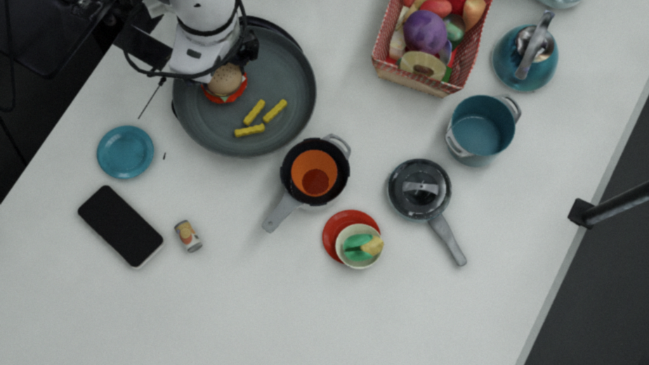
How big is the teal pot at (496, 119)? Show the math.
True span ≈ 13.1 cm
Edges: (468, 166), (493, 96)
Apparent span = √((493 − 468)² + (166 − 96)²) = 74 px
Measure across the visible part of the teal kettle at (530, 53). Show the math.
True span ≈ 12.0 cm
Edges: (516, 26), (547, 83)
Apparent span = √((547 − 516)² + (83 − 26)²) = 65 px
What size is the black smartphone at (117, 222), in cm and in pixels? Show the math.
True span ≈ 15.1 cm
Edges: (90, 196), (152, 256)
Apparent span = √((152 − 90)² + (256 − 196)²) = 86 px
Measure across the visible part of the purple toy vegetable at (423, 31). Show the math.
True span ≈ 7.9 cm
Edges: (403, 27), (447, 36)
Apparent span = √((447 − 403)² + (36 − 27)²) = 45 px
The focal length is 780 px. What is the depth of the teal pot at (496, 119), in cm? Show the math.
Depth = focal length × true span ÷ apparent span = 780 × 13.1 ÷ 74 = 138.1 cm
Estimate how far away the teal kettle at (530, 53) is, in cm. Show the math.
Depth = focal length × true span ÷ apparent span = 780 × 12.0 ÷ 65 = 144.0 cm
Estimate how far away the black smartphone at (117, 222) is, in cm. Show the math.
Depth = focal length × true span ÷ apparent span = 780 × 15.1 ÷ 86 = 137.0 cm
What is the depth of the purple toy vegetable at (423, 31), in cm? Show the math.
Depth = focal length × true span ÷ apparent span = 780 × 7.9 ÷ 45 = 136.9 cm
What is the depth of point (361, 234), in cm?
133.4
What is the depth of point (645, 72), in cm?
150.2
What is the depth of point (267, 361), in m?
1.317
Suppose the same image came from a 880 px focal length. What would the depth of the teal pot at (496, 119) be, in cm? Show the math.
Depth = focal length × true span ÷ apparent span = 880 × 13.1 ÷ 74 = 155.8 cm
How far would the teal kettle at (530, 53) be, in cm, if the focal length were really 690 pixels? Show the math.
Depth = focal length × true span ÷ apparent span = 690 × 12.0 ÷ 65 = 127.4 cm
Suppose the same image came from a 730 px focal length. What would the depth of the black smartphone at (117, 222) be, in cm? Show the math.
Depth = focal length × true span ÷ apparent span = 730 × 15.1 ÷ 86 = 128.2 cm
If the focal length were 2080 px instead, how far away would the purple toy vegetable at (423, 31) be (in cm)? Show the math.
Depth = focal length × true span ÷ apparent span = 2080 × 7.9 ÷ 45 = 365.2 cm
